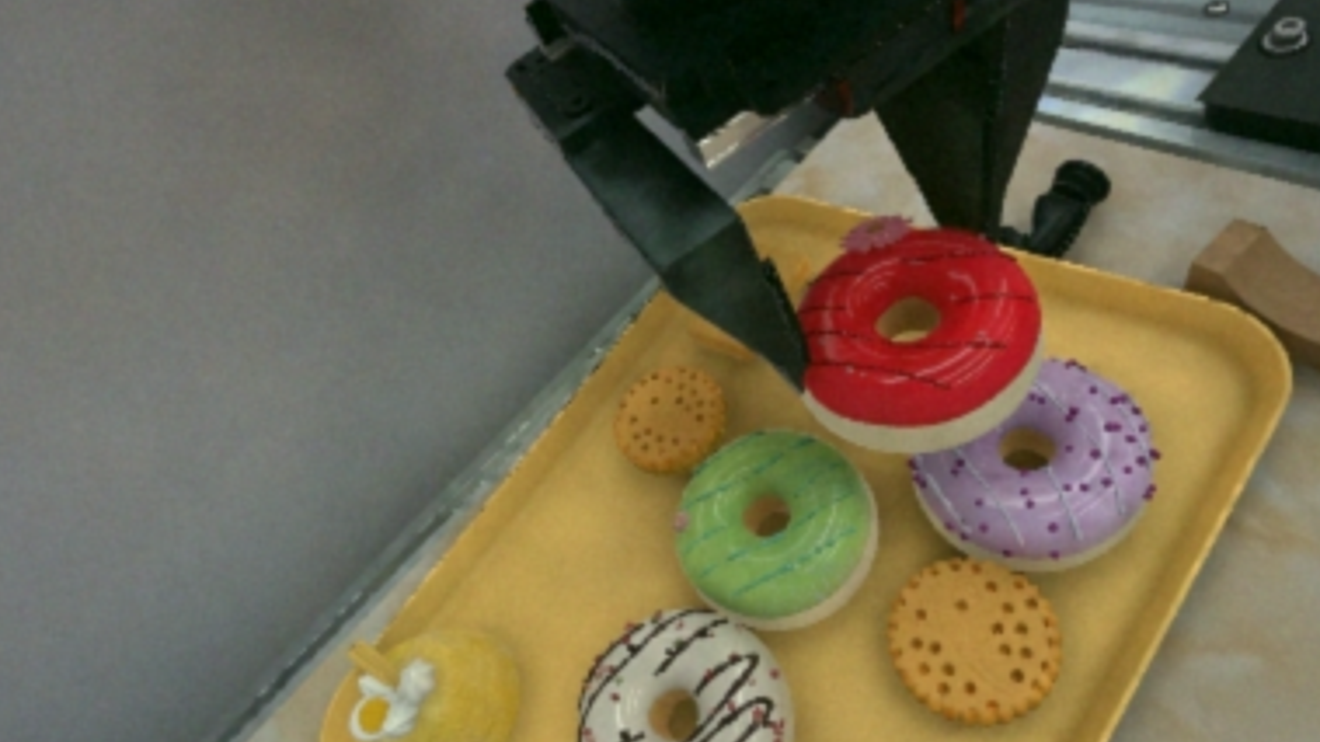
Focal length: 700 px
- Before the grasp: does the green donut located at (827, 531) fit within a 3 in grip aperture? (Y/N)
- Y
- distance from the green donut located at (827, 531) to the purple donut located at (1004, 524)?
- approximately 2.0 in
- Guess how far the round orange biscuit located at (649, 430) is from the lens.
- approximately 11.2 in
